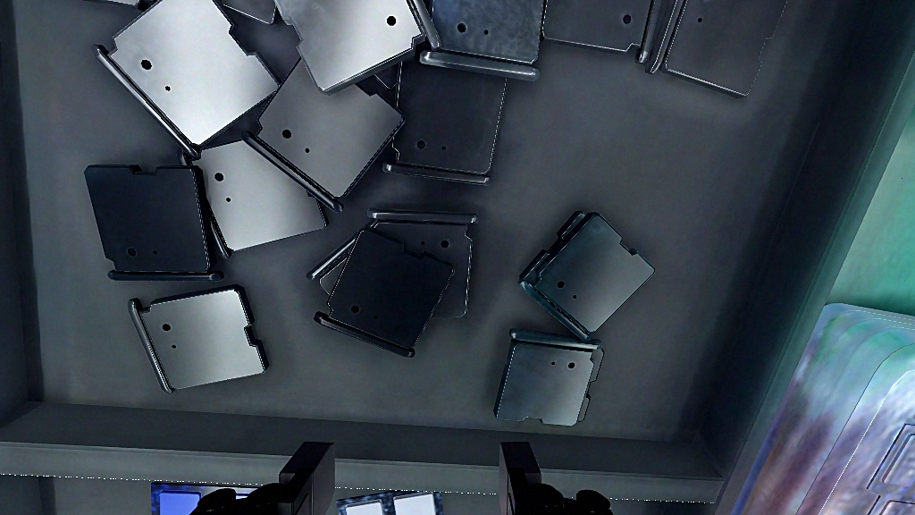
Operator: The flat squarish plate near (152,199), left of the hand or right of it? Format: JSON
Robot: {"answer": "left"}
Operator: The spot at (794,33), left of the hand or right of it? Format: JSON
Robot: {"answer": "right"}
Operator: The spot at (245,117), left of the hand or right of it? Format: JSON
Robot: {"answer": "left"}
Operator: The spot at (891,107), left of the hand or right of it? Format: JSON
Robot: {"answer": "right"}
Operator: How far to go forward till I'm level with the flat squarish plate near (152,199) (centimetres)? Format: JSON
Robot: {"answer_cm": 2.6}
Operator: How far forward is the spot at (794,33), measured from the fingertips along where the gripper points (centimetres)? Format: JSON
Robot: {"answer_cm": 4.6}
